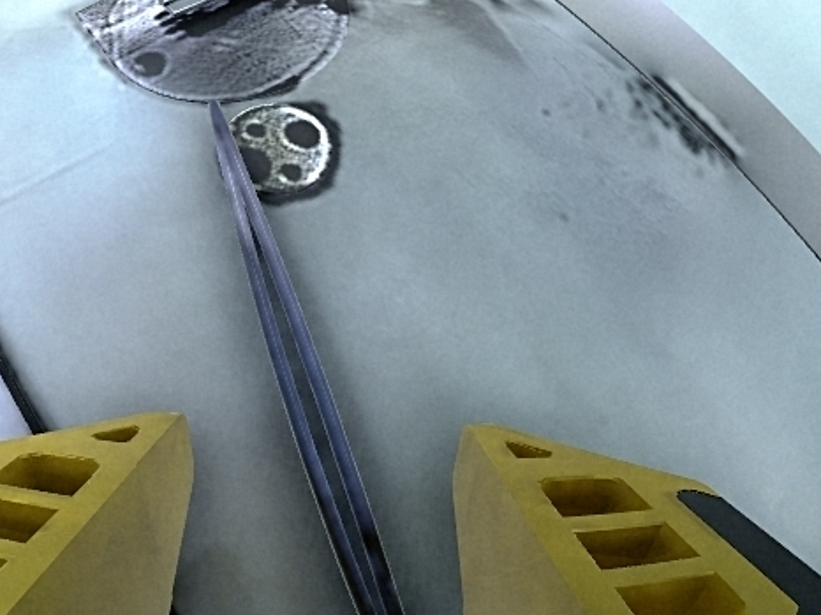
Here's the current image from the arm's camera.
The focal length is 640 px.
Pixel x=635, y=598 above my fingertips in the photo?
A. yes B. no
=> B.
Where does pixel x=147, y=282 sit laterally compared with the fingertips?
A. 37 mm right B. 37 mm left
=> B.
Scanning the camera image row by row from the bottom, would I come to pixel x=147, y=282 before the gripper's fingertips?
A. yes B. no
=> B.
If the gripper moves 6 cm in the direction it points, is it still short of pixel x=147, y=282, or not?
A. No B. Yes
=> A.
